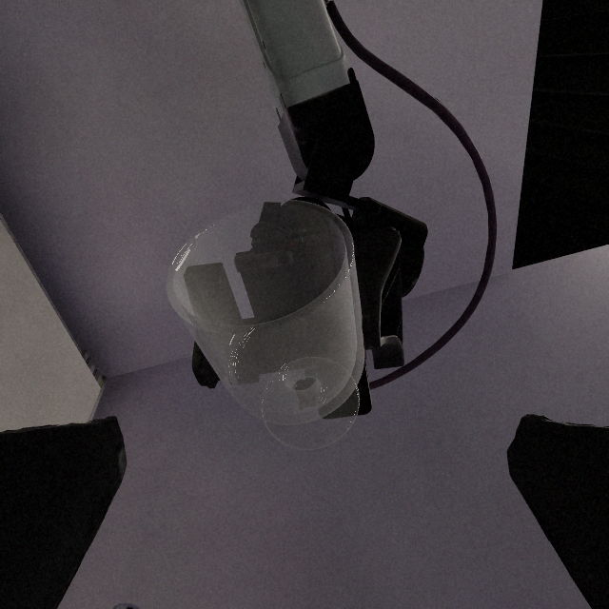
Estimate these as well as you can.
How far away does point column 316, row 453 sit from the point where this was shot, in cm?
Somewhere near 56.7 cm.
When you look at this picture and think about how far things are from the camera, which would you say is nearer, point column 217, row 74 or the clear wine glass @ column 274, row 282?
The nearer one is the clear wine glass @ column 274, row 282.
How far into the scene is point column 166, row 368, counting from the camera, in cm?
About 81.3 cm from the camera.
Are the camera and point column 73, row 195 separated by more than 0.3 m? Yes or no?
Yes
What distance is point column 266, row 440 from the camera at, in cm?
60.4 cm, roughly.
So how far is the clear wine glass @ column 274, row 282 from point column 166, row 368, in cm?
About 69.7 cm, straight-line.
